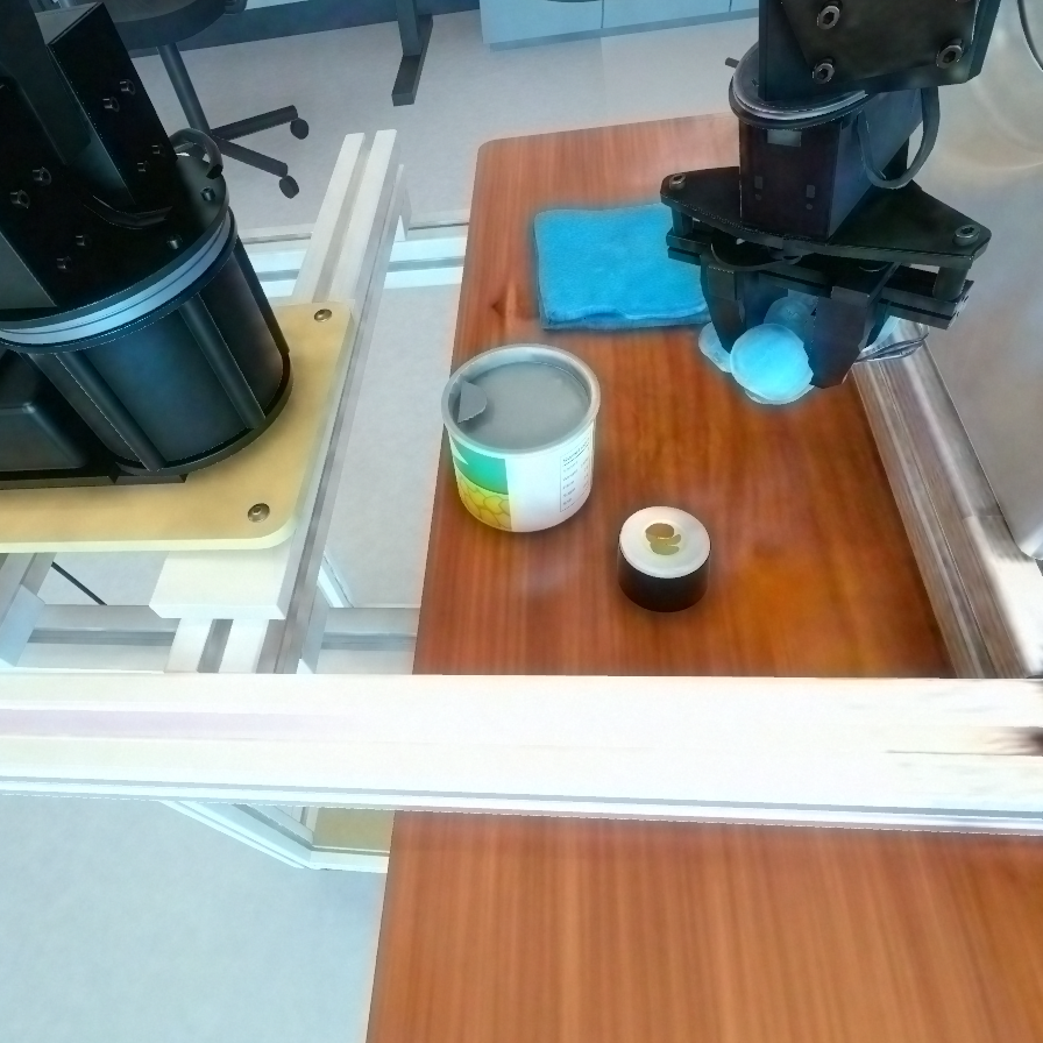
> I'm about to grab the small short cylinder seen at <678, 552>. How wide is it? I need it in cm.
Close to 3.4 cm.
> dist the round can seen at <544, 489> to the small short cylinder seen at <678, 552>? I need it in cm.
Roughly 6.0 cm in a straight line.
